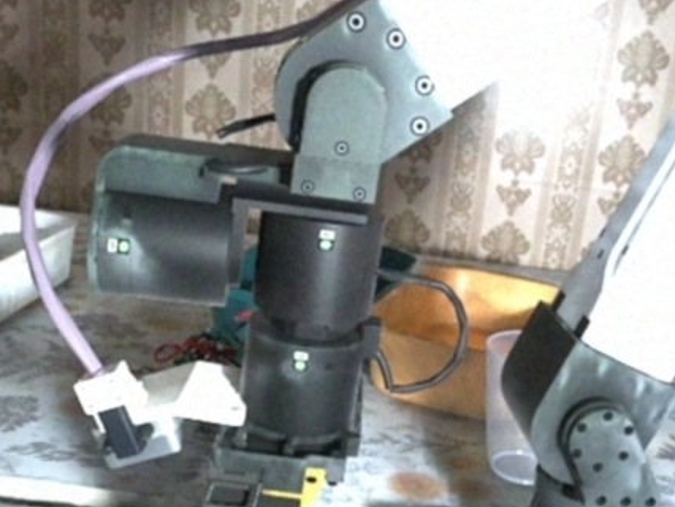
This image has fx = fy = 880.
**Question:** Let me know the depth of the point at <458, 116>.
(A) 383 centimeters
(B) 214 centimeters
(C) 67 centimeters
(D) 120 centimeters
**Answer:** D

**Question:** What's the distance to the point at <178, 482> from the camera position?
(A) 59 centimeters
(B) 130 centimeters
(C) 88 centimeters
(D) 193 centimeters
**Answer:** A

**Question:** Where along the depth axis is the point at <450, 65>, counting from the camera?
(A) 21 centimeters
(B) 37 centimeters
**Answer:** B

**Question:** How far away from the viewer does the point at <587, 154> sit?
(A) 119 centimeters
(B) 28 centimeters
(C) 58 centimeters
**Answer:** A

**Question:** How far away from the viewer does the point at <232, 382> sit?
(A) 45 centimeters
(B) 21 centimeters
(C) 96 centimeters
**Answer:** A

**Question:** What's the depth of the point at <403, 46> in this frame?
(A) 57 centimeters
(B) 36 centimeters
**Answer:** B

